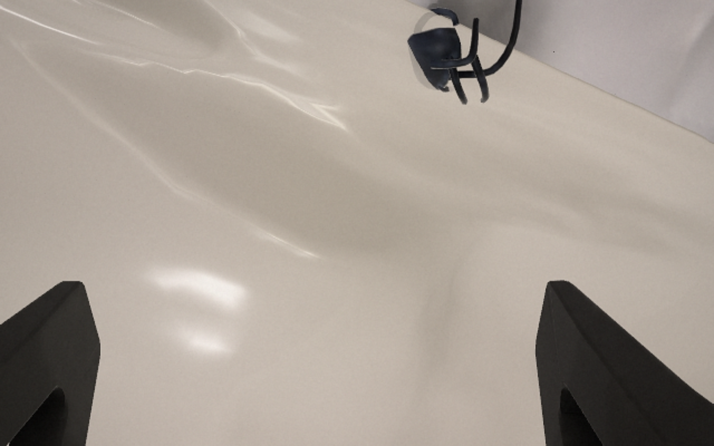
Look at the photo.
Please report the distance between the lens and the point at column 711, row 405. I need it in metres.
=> 0.080 m
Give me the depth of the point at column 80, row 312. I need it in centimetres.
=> 11.3 cm
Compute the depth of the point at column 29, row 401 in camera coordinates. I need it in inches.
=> 3.8 in
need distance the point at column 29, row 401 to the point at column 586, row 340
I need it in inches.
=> 2.6 in
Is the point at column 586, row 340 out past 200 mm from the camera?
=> no
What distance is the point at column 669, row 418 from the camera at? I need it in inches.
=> 3.1 in
